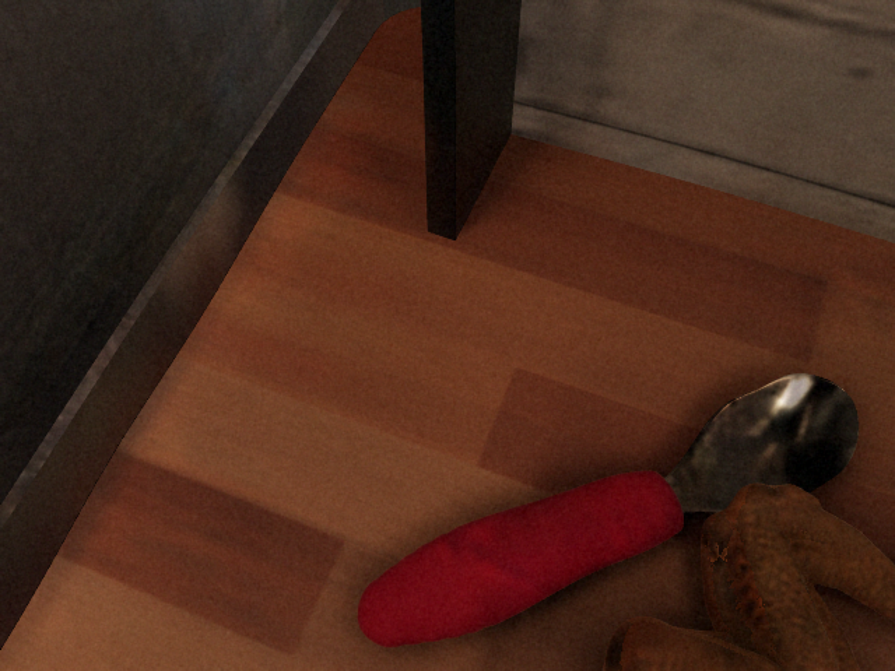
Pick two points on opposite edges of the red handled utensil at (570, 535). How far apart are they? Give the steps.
True size: about 13.1 cm
Edge pixels: (362, 630), (855, 407)
Apparent size = sqrt((855 - 362)^2 + (630 - 407)^2) = 541 px
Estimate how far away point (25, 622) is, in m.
0.20
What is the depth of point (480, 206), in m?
0.26
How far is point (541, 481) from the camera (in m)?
0.22
